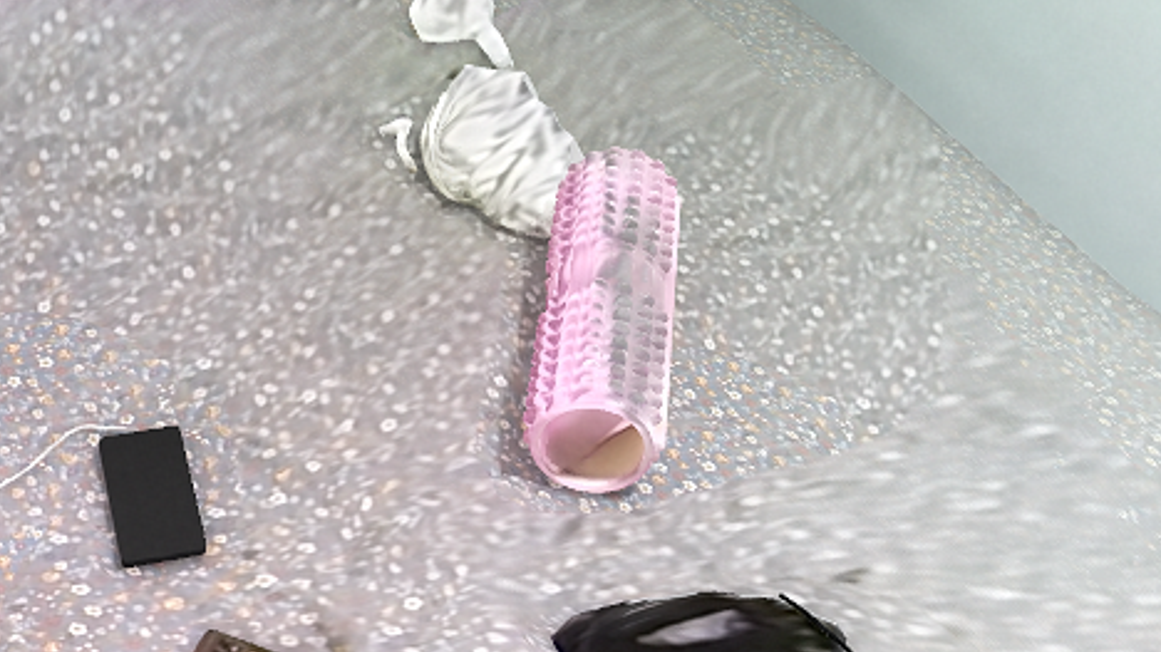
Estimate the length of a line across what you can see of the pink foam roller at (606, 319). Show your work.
Physical size ≈ 12.4 cm
Opposite edges: (538, 315), (671, 324)
Size in pixels = sqrt((671 - 538)^2 + (324 - 315)^2) = 133 px
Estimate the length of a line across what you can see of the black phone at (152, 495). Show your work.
Physical size ≈ 7.3 cm
Opposite edges: (109, 504), (193, 487)
Size in pixels = sqrt((193 - 109)^2 + (504 - 487)^2) = 86 px
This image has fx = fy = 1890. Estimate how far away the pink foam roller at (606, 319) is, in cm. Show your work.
Depth = focal length * physical size / size in pixels = 1890 * 12.4 / 133 = 176.2 cm
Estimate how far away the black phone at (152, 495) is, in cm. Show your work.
Depth = focal length * physical size / size in pixels = 1890 * 7.3 / 86 = 160.4 cm
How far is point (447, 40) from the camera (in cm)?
221.0
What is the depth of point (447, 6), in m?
2.212
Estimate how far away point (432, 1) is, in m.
2.215
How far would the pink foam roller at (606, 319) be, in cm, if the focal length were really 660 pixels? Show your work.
Depth = focal length * physical size / size in pixels = 660 * 12.4 / 133 = 61.5 cm
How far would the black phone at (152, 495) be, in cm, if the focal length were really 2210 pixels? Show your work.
Depth = focal length * physical size / size in pixels = 2210 * 7.3 / 86 = 187.6 cm
